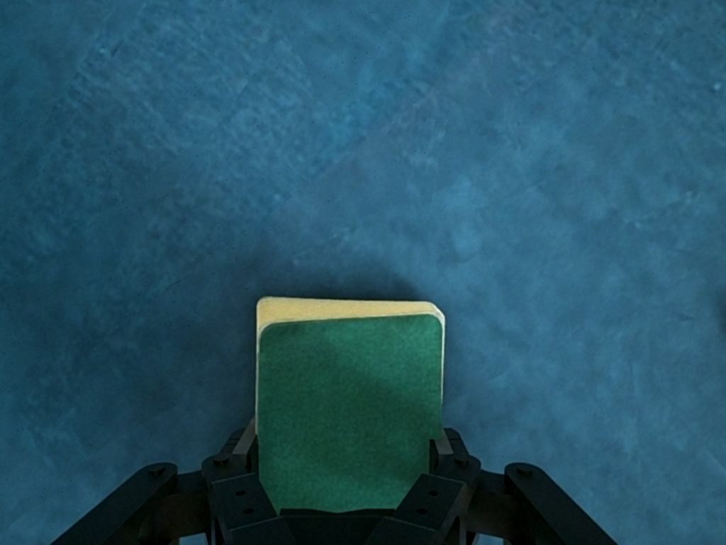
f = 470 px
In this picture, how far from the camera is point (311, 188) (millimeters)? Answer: About 206 millimeters
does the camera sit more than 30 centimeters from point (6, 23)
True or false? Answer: False
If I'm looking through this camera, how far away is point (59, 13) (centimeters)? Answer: About 19.7 centimeters
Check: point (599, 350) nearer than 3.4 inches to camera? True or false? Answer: False
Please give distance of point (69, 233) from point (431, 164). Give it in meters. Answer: About 0.160 meters
